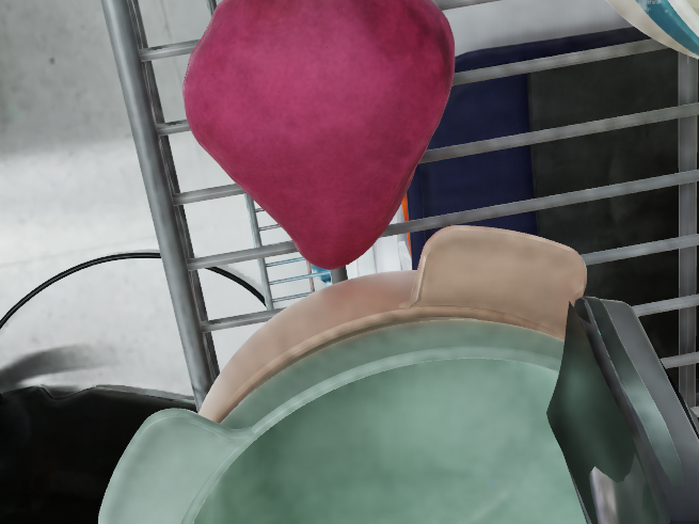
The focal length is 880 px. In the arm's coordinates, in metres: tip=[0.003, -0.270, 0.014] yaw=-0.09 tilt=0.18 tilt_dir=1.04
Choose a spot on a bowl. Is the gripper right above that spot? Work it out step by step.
Bowl: at (448, 270)
Going straight down, the gripper lands at: (260, 166)
Offset right in the image ≈ 0.041 m
Offset up in the image ≈ -0.021 m
Image right, in the arm's axes = (cos(yaw), sin(yaw)) = (cos(-0.09), sin(-0.09)) = (0.996, -0.090)
Image up, in the arm's axes = (-sin(yaw), cos(yaw)) = (0.090, 0.996)
Move = offset right * image right + offset up * image up = 0.041 * (0.996, -0.090) + (-0.021) * (0.090, 0.996) = (0.039, -0.025) m
New position = tip + move = (0.003, -0.270) + (0.039, -0.025) = (0.042, -0.295) m
Distance to move = sqrt(0.039^2 + (-0.025)^2) = 0.046 m
Lined up (within 0.02 m)? 0.046 >= 0.02, so no
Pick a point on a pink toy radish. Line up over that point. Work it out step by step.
Pink toy radish: at (312, 100)
Going straight down, the gripper lands at: (260, 166)
Offset right in the image ≈ 0.011 m
Offset up in the image ≈ 0.016 m
Image right, in the arm's axes = (cos(yaw), sin(yaw)) = (cos(-0.09), sin(-0.09)) = (0.996, -0.090)
Image up, in the arm's axes = (-sin(yaw), cos(yaw)) = (0.090, 0.996)
Move = offset right * image right + offset up * image up = 0.011 * (0.996, -0.090) + 0.016 * (0.090, 0.996) = (0.012, 0.015) m
New position = tip + move = (0.003, -0.270) + (0.012, 0.015) = (0.015, -0.255) m
Distance to move = sqrt(0.012^2 + 0.015^2) = 0.019 m
Lined up before moving (within 0.02 m)? 0.019 < 0.02, so yes
